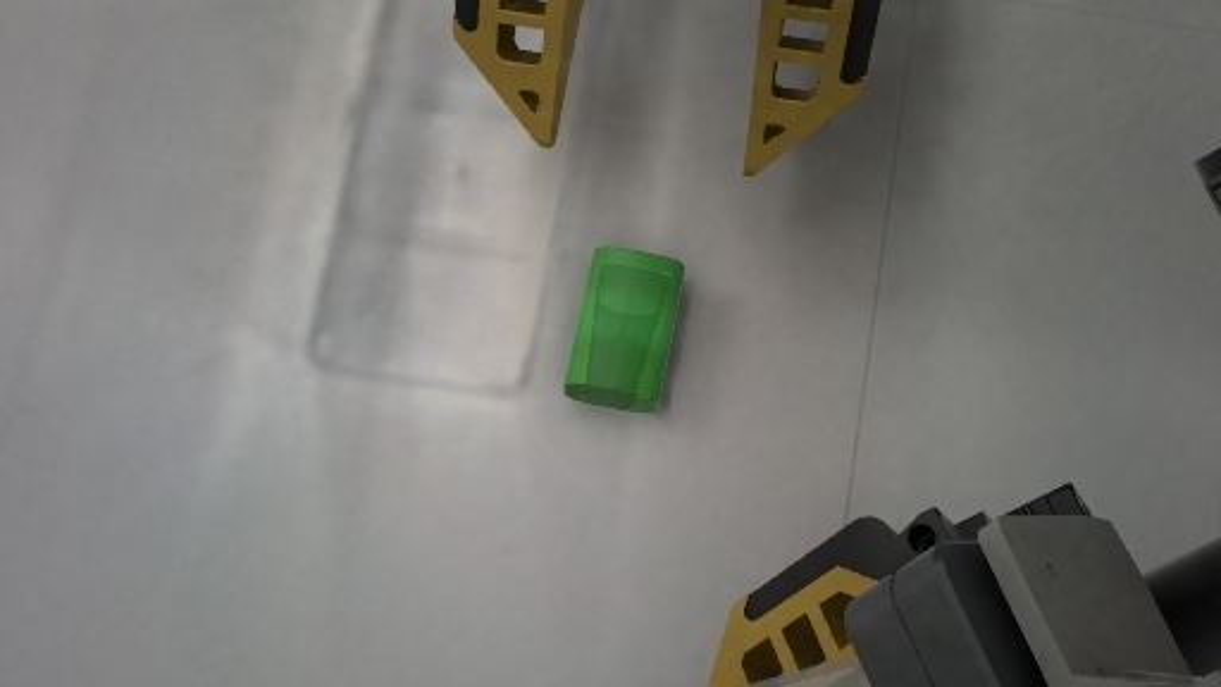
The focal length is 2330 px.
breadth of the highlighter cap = 2.4 centimetres
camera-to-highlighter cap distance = 57.8 centimetres
